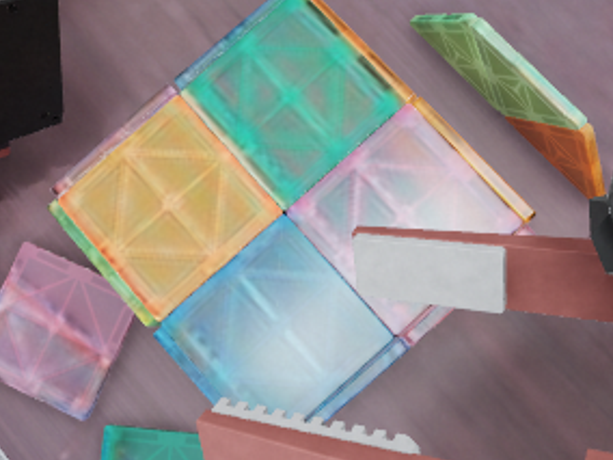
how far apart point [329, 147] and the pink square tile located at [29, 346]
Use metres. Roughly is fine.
0.20

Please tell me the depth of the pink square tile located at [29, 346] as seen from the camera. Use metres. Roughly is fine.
0.42

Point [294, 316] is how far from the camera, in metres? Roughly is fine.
0.34

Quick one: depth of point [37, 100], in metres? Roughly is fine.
0.36

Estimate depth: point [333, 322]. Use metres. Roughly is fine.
0.34

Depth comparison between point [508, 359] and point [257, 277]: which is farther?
point [508, 359]

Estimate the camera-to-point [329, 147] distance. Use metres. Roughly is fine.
0.35

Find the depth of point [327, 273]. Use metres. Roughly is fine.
0.34

